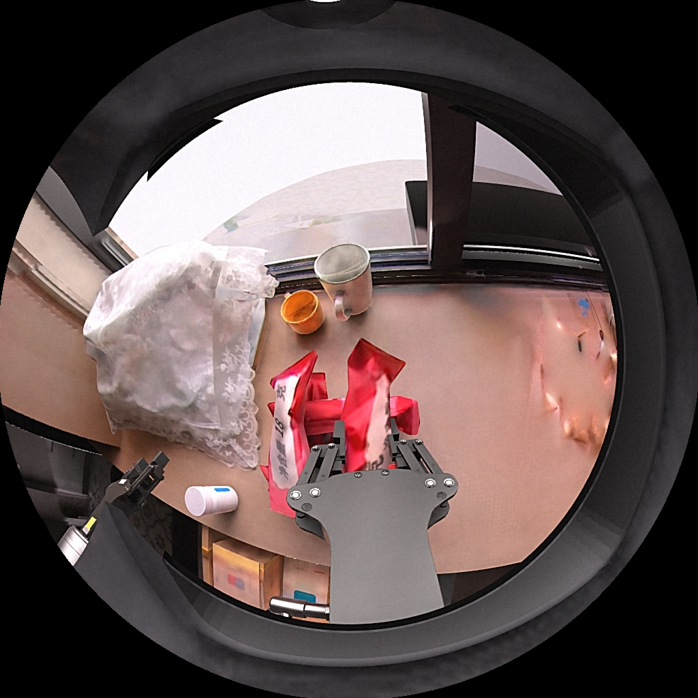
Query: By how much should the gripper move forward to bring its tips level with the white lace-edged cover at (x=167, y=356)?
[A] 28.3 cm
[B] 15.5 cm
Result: [B]
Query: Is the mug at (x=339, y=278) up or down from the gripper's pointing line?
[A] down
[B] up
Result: [B]
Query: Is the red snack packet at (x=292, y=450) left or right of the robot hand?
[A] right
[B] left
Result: [B]
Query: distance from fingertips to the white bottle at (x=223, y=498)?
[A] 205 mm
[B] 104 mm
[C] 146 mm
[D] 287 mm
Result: [D]
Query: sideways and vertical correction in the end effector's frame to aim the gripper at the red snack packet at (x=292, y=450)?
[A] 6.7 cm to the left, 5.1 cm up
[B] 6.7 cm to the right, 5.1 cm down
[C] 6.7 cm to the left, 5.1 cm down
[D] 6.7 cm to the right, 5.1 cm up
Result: [C]
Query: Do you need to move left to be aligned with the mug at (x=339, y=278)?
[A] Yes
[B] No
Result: [A]
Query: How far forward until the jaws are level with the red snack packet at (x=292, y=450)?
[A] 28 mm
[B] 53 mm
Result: [A]
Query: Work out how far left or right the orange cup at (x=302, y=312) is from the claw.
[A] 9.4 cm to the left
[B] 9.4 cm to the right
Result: [A]
